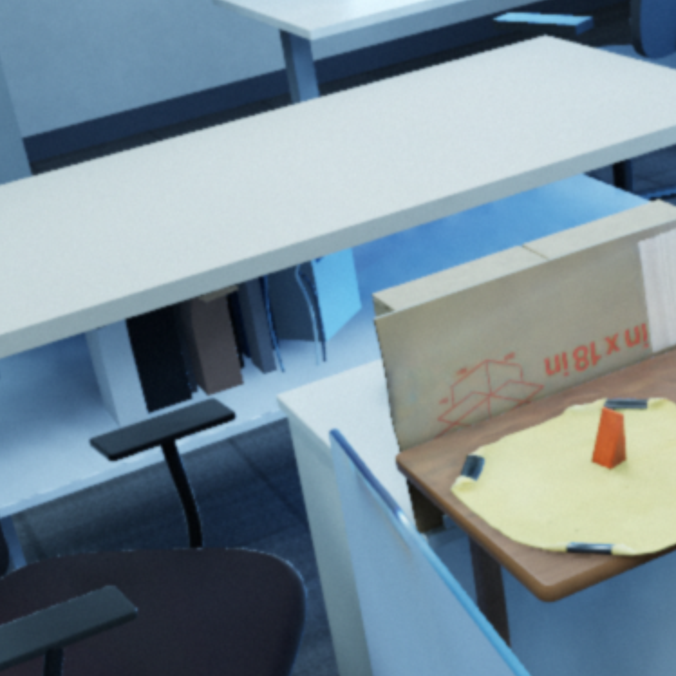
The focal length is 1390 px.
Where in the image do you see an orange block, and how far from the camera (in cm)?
[613, 423], 150.2 cm

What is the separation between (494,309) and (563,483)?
0.24 metres

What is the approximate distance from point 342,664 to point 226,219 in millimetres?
759

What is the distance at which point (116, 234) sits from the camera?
2361 millimetres

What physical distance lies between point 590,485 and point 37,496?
1.01 meters

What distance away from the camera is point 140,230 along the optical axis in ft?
7.74

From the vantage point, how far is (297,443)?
2.07 meters

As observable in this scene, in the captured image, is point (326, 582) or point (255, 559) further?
point (326, 582)

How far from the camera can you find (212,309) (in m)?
2.33

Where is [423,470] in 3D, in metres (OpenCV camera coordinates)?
(0.097, 0.151, 1.571)

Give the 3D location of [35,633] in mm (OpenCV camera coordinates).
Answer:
(-338, 330, 1546)

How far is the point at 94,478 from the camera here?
2198mm

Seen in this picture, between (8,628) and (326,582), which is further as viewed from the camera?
(326,582)

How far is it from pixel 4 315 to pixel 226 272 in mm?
340

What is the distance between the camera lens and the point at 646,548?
1361 mm

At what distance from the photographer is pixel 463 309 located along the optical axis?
1617 mm

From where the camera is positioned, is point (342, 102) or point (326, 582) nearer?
point (326, 582)

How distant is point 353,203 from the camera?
7.589 ft

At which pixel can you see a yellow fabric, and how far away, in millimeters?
(559,483), 1497 millimeters
